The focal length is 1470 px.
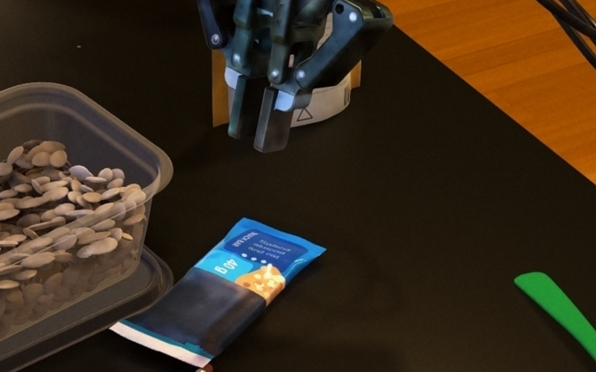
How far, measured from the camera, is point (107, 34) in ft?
3.71

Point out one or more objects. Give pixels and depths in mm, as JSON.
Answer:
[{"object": "blue snack packet", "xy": [186, 309], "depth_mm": 854}]

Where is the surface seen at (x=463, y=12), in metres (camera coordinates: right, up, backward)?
(0.305, 0.320, -2.711)

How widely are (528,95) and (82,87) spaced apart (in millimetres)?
1526

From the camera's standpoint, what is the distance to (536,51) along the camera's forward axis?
2.61 meters

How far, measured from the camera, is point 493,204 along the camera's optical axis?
38.54 inches

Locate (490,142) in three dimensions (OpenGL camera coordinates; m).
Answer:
(0.136, 0.031, -1.039)

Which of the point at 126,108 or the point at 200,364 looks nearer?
the point at 200,364

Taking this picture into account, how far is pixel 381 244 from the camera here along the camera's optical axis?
937 mm

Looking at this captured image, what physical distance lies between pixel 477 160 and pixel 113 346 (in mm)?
308

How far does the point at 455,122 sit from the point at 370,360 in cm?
26.4

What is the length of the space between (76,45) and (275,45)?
352 mm

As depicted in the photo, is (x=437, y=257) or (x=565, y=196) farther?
(x=565, y=196)

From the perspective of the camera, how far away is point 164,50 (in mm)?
1115

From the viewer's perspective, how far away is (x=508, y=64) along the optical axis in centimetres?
257.1

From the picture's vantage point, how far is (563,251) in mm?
942

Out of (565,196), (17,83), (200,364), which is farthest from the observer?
(17,83)

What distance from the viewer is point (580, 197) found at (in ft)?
3.25
